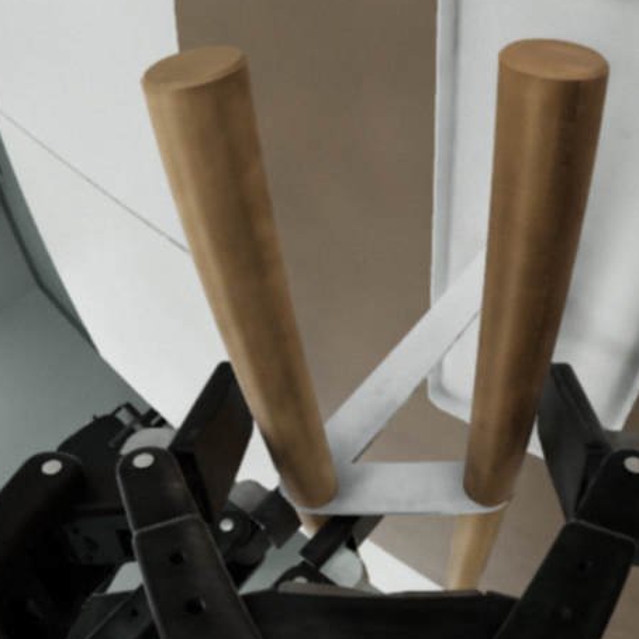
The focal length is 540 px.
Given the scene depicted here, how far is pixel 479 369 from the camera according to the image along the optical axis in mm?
104

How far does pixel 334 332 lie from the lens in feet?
1.52

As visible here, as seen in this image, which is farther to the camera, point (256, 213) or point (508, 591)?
point (508, 591)

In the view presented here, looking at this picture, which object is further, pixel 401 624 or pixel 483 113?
pixel 483 113

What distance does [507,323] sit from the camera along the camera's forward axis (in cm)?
8.7

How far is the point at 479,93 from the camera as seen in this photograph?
180 millimetres

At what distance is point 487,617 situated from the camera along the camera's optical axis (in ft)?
0.21

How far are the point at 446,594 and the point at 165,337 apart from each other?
0.83m

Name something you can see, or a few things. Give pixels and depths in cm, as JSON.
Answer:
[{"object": "white stand", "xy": [573, 182], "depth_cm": 6.5}]

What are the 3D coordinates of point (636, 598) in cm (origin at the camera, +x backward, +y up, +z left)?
(-42.4, -29.0, -29.3)

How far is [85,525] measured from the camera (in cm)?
9.2

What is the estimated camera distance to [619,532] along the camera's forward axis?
0.07 m

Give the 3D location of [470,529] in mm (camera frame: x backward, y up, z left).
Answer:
(-156, -66, -44)

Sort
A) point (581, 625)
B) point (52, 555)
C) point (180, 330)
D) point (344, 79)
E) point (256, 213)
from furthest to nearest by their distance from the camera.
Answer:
point (180, 330) → point (344, 79) → point (52, 555) → point (256, 213) → point (581, 625)

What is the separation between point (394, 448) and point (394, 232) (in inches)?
10.51

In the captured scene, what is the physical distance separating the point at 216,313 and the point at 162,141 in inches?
1.30

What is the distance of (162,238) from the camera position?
0.61m

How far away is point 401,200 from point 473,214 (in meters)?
0.10
